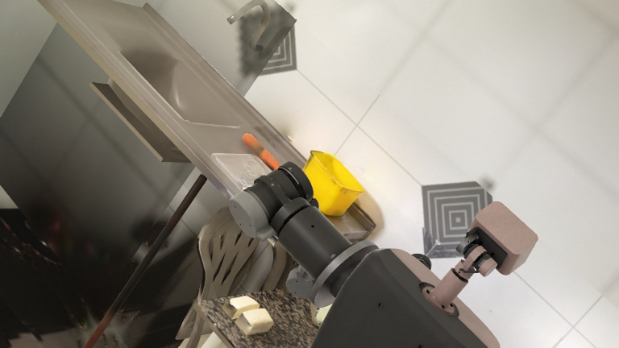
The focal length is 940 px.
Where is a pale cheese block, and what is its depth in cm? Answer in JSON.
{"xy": [250, 326], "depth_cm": 229.3}
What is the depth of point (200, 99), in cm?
305.1
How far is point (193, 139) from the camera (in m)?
2.638
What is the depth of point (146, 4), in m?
3.319
